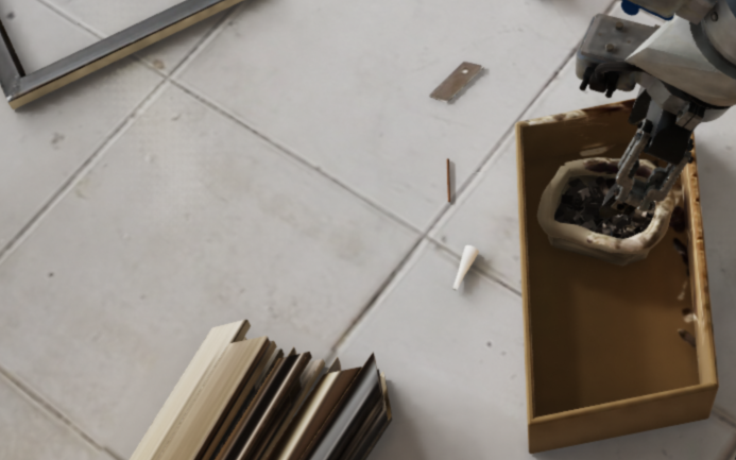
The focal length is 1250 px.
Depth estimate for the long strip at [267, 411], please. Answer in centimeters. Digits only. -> 94.4
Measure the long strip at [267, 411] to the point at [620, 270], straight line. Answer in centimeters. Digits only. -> 30.6
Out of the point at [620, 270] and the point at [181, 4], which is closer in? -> point at [620, 270]
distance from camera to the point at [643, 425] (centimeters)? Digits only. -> 93.8
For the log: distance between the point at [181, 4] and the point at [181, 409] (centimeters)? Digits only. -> 42.1
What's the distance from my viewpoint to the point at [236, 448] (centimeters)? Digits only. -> 93.3
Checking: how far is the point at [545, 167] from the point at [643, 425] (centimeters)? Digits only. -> 24.3
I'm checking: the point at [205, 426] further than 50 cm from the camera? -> Yes.
